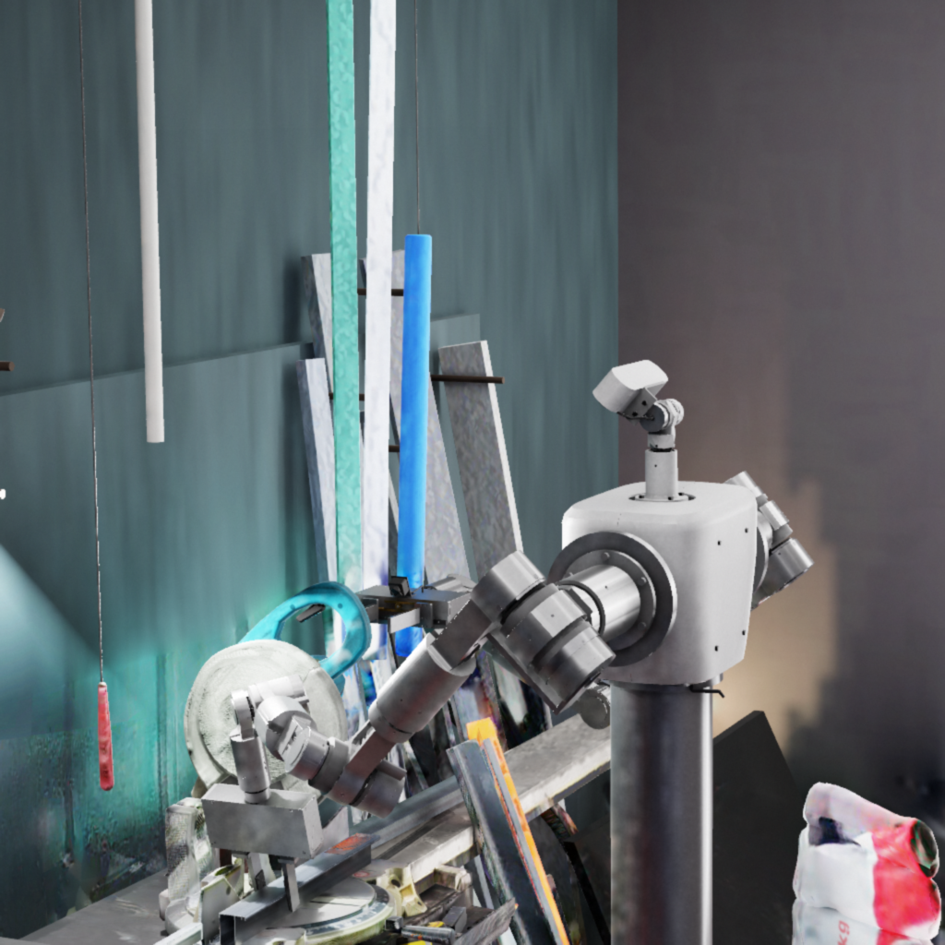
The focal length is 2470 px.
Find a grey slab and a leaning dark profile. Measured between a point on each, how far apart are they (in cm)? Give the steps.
Grey slab: pixel (486, 488), depth ≈ 506.0 cm
Leaning dark profile: pixel (487, 759), depth ≈ 413.0 cm
Difference across the image ≈ 44.8 cm
Depth difference = 506.0 − 413.0 = 93.0 cm
Total distance = √(difference across the image² + depth difference²) = √(44.8² + 93.0²) = 103.2 cm
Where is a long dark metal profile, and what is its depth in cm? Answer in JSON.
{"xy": [346, 852], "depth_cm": 376.7}
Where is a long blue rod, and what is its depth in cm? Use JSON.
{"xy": [420, 248], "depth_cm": 406.4}
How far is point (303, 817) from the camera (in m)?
3.482
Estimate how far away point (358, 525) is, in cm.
419.5
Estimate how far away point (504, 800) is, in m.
4.088
